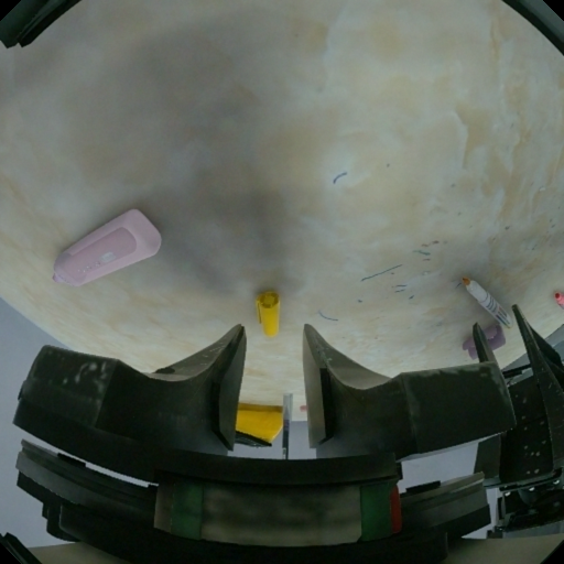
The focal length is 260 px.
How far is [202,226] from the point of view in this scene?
0.369 feet

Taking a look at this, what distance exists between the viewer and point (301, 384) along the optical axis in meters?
0.34

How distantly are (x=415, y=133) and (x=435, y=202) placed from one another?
35 millimetres

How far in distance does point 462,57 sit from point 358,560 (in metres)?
0.12

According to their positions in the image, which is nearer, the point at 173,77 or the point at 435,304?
the point at 173,77

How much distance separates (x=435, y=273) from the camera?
0.14 m

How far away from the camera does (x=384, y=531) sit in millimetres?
18

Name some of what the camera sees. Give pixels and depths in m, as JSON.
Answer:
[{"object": "pink marker", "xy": [128, 249], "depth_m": 0.102}, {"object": "white pen", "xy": [507, 321], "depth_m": 0.172}]

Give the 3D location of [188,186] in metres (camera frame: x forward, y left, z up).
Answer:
(0.095, 0.037, 0.037)

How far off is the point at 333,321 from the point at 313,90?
5.84 inches

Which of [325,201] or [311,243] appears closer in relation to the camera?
[325,201]

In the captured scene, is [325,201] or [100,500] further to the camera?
[325,201]

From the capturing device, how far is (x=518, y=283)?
0.473ft

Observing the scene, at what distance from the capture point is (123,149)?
0.08 meters

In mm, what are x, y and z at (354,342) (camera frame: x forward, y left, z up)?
(215, -61, -51)

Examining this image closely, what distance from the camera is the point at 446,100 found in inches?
2.42

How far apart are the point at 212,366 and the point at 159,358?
227 mm

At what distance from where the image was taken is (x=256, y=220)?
0.11 meters
